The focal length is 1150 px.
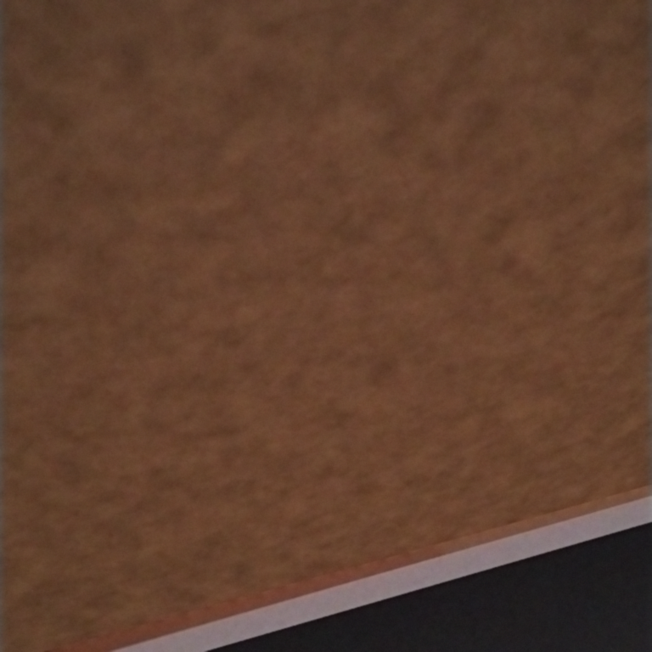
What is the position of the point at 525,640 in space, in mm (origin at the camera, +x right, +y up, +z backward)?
(53, -83, -306)

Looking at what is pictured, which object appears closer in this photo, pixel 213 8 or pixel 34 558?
pixel 213 8

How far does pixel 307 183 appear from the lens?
168mm

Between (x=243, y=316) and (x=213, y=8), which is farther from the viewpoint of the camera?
(x=243, y=316)

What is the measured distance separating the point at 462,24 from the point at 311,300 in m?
0.052

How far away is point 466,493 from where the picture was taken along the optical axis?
0.243 m

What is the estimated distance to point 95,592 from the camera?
0.232 m

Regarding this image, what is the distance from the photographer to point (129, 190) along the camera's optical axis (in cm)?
16.0

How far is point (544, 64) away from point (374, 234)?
0.036 meters

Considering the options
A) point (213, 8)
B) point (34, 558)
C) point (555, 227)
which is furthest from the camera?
point (34, 558)

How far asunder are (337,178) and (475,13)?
3.1 cm

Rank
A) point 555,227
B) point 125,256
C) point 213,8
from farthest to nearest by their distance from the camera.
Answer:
point 555,227, point 125,256, point 213,8

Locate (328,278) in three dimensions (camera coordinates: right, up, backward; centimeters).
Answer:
(0.0, 0.8, -18.3)

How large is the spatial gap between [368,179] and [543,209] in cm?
3.3

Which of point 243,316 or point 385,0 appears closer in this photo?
point 385,0

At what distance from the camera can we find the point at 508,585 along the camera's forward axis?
0.916ft

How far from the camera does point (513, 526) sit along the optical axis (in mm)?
257

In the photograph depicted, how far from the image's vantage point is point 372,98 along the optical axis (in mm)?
159

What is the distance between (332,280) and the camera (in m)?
0.184

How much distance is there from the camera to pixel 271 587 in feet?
0.819

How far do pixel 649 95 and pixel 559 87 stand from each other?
0.053ft

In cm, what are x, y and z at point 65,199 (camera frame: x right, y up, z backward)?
(-3.6, 1.7, -15.8)

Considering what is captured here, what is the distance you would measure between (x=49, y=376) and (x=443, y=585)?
0.408ft
